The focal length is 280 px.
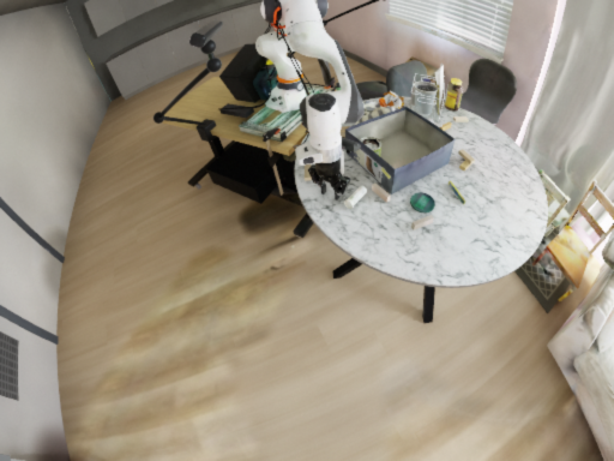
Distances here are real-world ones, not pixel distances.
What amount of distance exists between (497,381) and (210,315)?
1644mm

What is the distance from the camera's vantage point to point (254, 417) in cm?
114.9

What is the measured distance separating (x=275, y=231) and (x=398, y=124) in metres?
1.051

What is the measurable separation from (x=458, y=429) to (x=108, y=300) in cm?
233.5

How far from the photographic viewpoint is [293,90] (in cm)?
116.4

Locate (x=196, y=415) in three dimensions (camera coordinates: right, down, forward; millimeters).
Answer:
(-587, 981, 1160)

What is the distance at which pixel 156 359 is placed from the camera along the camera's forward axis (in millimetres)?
1361

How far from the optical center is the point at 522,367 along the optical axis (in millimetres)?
1059

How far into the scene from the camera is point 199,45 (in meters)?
0.440

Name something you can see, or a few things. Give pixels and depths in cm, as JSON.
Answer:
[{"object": "yellow lidded container", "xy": [455, 95], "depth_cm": 108.8}, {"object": "open box", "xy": [409, 132], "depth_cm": 106.9}]

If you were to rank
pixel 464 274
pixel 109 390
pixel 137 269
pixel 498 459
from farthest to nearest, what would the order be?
pixel 137 269 → pixel 109 390 → pixel 498 459 → pixel 464 274

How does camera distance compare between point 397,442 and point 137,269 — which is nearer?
point 397,442

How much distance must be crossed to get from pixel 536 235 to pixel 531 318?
88.2 centimetres

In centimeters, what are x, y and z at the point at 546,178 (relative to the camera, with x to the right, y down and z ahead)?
(134.3, -29.3, 113.2)

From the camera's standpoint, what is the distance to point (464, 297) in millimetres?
1368

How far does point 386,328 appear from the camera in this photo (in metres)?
1.345

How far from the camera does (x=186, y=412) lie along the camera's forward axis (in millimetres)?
1172

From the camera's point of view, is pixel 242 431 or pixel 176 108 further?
pixel 176 108
